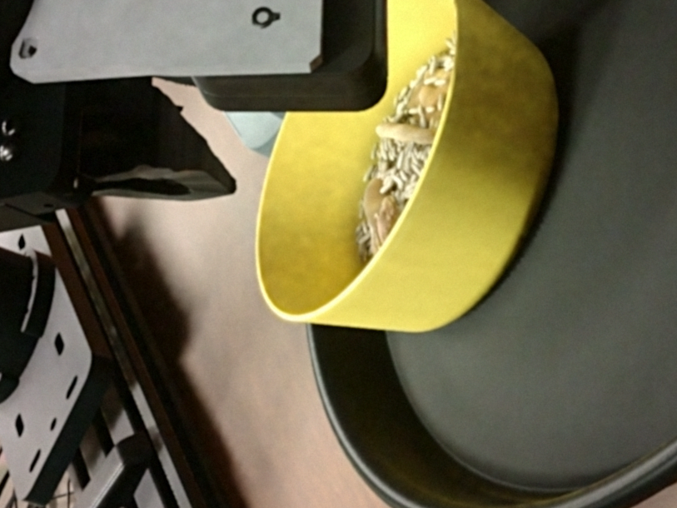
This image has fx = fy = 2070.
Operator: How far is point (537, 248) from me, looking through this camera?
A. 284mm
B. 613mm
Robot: B
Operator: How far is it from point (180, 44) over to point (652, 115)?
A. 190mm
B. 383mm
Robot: A
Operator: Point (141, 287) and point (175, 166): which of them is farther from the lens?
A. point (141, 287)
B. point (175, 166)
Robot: A
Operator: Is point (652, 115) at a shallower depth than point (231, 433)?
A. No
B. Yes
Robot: B
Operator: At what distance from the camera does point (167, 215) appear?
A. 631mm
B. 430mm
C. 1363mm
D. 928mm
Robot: D
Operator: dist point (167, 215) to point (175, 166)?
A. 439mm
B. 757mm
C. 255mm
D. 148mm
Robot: A
